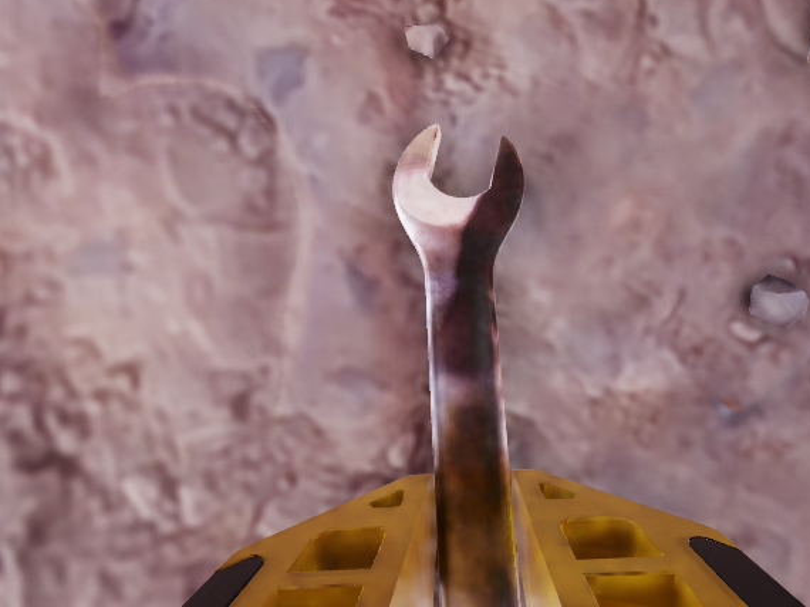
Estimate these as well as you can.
What is the forward (approach-axis) distance from the jaw tips to the small stone at 776,294?
a) 61 mm b) 131 mm c) 28 mm d) 13 mm
c)
In the left-right direction, how far is the small stone at 776,294 from the fingers?
a) left 75 mm b) right 75 mm
b)
